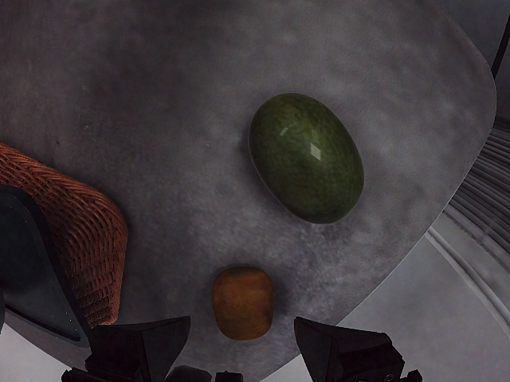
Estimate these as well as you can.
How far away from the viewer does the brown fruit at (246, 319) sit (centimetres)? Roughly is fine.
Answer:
18 centimetres
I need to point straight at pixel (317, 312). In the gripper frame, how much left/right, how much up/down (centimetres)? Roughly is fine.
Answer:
8 centimetres right, 3 centimetres down
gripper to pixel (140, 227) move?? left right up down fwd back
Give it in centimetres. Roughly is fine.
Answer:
9 centimetres left, 7 centimetres up, 3 centimetres forward
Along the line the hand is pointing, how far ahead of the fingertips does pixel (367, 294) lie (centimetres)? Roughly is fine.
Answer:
7 centimetres
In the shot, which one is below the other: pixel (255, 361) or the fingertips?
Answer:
Pixel (255, 361)
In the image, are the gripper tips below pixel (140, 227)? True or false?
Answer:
True
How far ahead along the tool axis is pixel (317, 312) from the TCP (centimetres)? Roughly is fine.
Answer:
7 centimetres
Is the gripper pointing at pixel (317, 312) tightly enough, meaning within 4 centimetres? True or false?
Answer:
False
